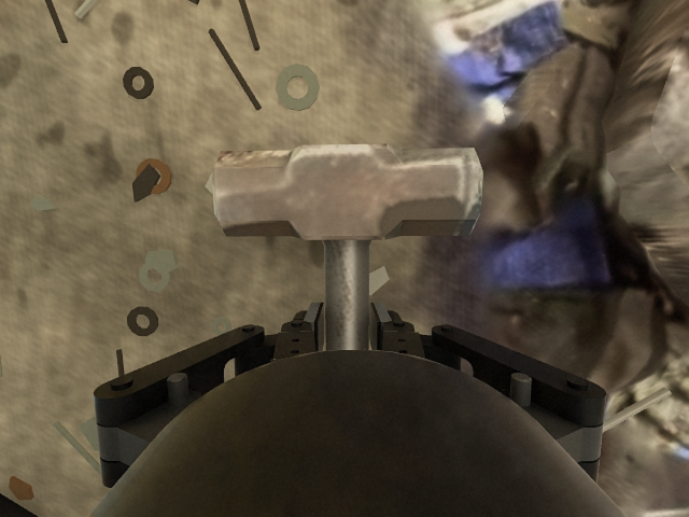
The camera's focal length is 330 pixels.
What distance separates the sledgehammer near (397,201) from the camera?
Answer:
The sledgehammer near (397,201) sits about 136 millimetres away.
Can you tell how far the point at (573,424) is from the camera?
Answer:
Roughly 82 millimetres from the viewpoint.
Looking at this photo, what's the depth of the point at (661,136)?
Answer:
145 millimetres from the camera.
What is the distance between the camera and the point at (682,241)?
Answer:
I'd estimate 169 millimetres.
